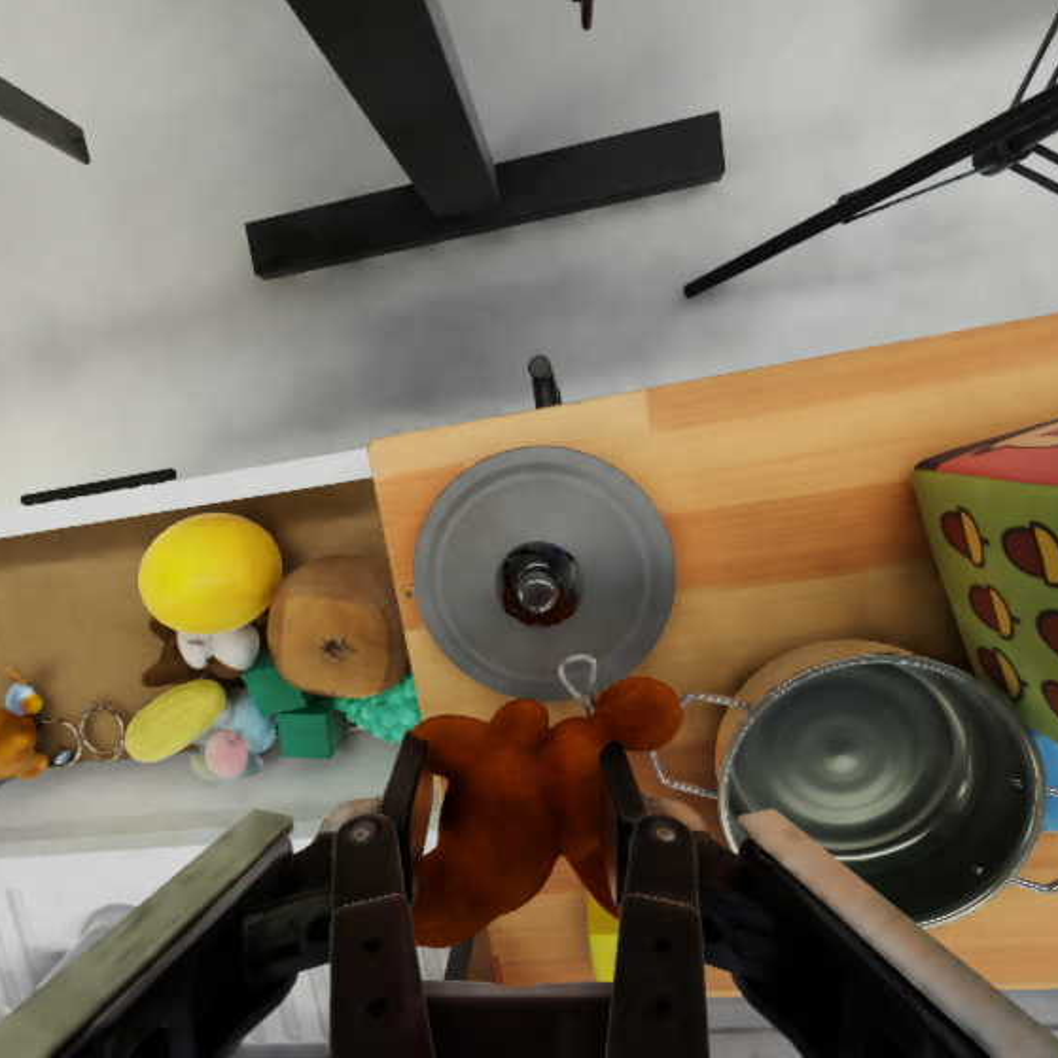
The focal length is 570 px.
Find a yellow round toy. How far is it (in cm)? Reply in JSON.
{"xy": [209, 549], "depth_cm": 27.4}
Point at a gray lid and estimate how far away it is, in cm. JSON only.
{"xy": [600, 591], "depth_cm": 20.2}
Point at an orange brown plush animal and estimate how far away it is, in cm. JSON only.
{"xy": [506, 824], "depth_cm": 13.4}
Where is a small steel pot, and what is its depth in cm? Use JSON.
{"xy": [915, 756], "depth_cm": 20.7}
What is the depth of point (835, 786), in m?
0.212
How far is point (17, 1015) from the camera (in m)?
0.071
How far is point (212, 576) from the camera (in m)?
0.269
